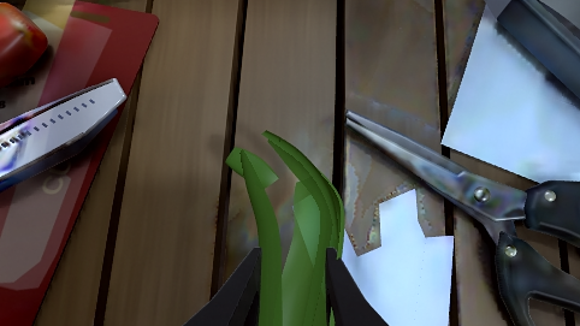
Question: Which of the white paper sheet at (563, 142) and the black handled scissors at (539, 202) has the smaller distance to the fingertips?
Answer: The black handled scissors

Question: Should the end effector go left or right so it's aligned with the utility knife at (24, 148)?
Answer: Left

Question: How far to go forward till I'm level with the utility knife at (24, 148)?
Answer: About 4.3 cm

